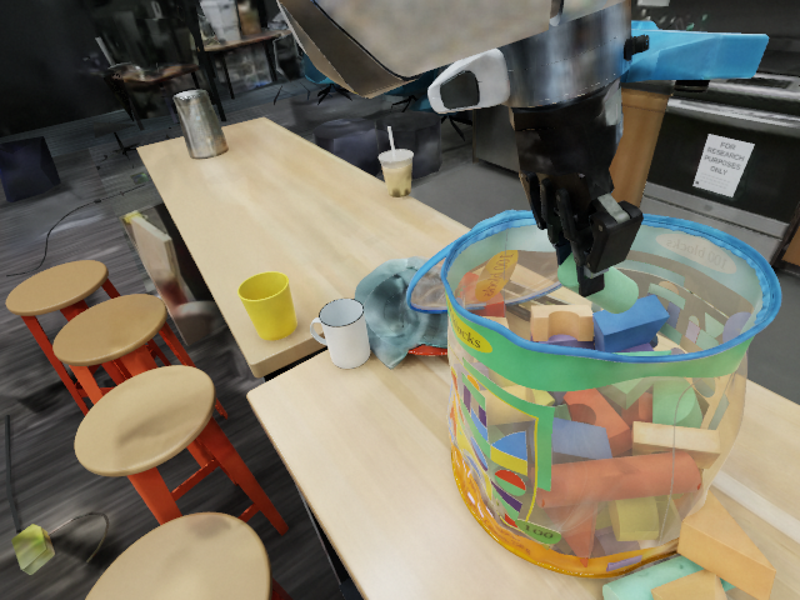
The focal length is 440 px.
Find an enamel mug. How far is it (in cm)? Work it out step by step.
Position in the image: (353, 340)
Edges: (333, 300), (344, 368)
Size in the image = √((344 - 333)² + (368 - 300)²) = 69 px
True size ≈ 11.6 cm
Distance = focal length · true size / size in the image = 440 · 11.6 / 69 = 74.0 cm
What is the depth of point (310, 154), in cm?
166.0
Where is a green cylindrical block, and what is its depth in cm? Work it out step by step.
Position in the image: (618, 303)
Edges: (603, 309), (626, 276)
Size in the image = √((626 - 603)² + (309 - 276)²) = 40 px
True size ≈ 3.7 cm
Distance = focal length · true size / size in the image = 440 · 3.7 / 40 = 40.7 cm
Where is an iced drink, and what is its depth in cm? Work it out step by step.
Position in the image: (398, 159)
Edges: (380, 161), (412, 163)
Size in the image = √((412 - 380)² + (163 - 161)²) = 32 px
True size ≈ 8.9 cm
Distance = focal length · true size / size in the image = 440 · 8.9 / 32 = 122.4 cm
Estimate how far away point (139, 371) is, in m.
1.441
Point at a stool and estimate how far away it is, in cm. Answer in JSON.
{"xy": [150, 425], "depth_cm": 111.2}
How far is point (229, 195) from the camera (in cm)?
140.8
